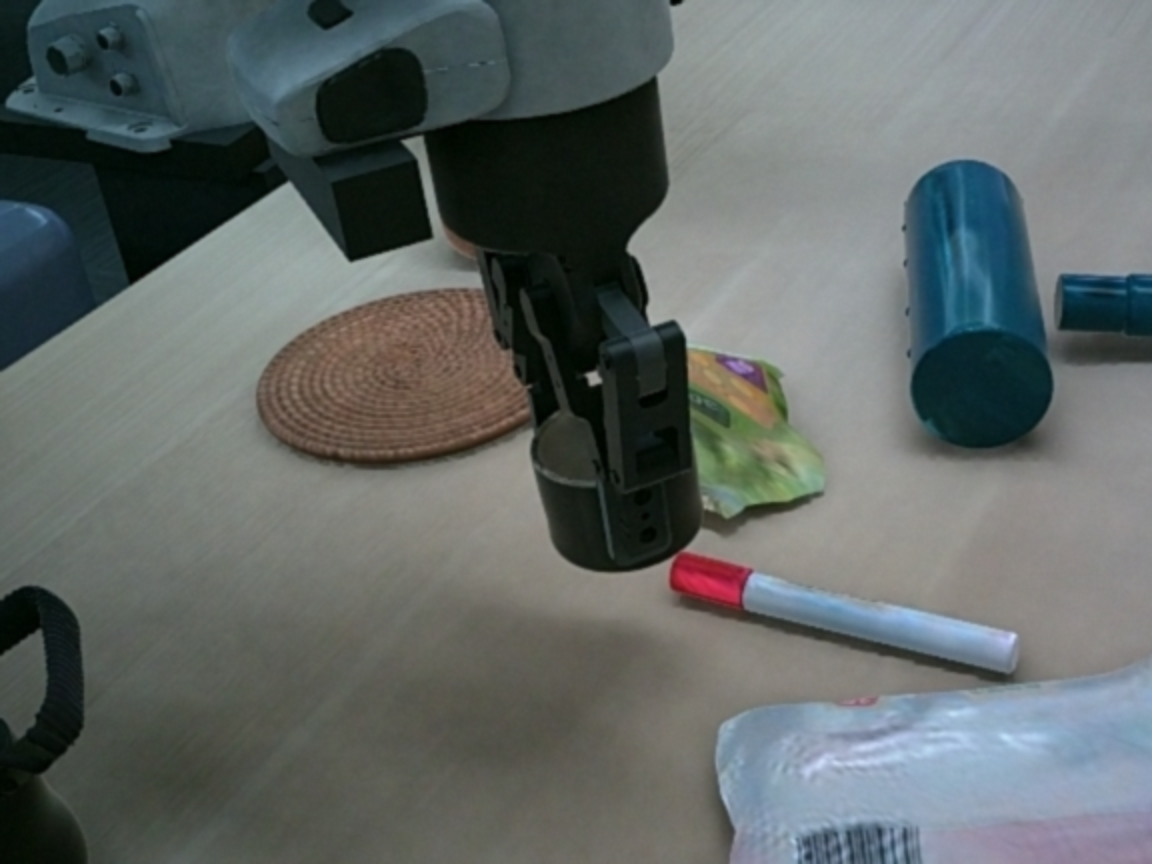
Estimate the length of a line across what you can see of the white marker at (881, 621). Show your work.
Real size ≈ 11.1 cm
Endpoints: (744, 589), (1017, 654)
Apparent size = √((1017 − 744)² + (654 − 589)²) = 281 px
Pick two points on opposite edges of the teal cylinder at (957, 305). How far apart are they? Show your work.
Real size ≈ 6.1 cm
Endpoints: (906, 310), (1039, 298)
Apparent size = √((1039 − 906)² + (310 − 298)²) = 134 px
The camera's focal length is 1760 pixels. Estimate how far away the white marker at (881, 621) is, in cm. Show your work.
Depth = focal length × real size ÷ apparent size = 1760 × 11.1 ÷ 281 = 69.5 cm
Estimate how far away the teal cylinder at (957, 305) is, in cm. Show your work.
Depth = focal length × real size ÷ apparent size = 1760 × 6.1 ÷ 134 = 80.1 cm
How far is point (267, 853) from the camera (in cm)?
60.8
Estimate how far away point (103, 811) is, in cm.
63.1
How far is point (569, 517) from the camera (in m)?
0.613
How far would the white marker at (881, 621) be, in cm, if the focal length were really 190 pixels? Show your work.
Depth = focal length × real size ÷ apparent size = 190 × 11.1 ÷ 281 = 7.5 cm
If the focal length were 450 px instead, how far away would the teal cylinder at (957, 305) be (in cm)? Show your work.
Depth = focal length × real size ÷ apparent size = 450 × 6.1 ÷ 134 = 20.5 cm
